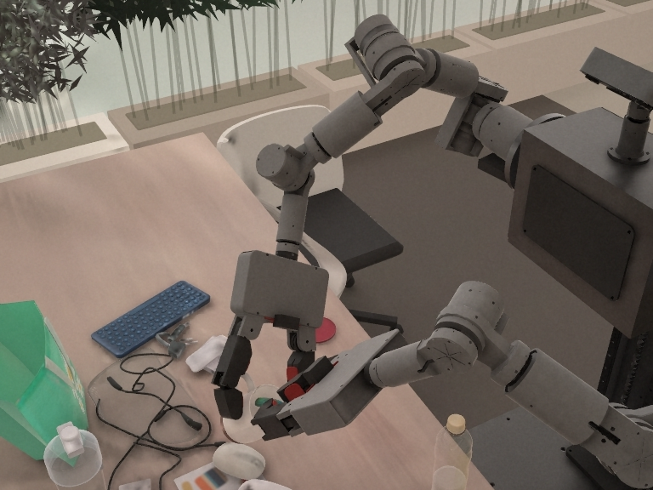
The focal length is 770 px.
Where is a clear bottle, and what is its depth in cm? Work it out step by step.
Pixel: (447, 470)
Edges: (434, 456), (470, 459)
Size in pixels = √((470 − 434)² + (459 − 456)²) = 36 px
True size ≈ 6.0 cm
Distance from the camera = focal length × true size / size in pixels = 770 × 6.0 / 36 = 128.3 cm
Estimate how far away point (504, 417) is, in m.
2.005
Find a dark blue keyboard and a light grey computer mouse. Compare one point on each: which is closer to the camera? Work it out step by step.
Dark blue keyboard: pixel (144, 331), depth ≈ 177.2 cm
Light grey computer mouse: pixel (229, 463), depth ≈ 144.5 cm
Compare the depths: 144.5 < 177.2
Closer: light grey computer mouse
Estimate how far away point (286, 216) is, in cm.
142.7
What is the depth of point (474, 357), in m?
0.949
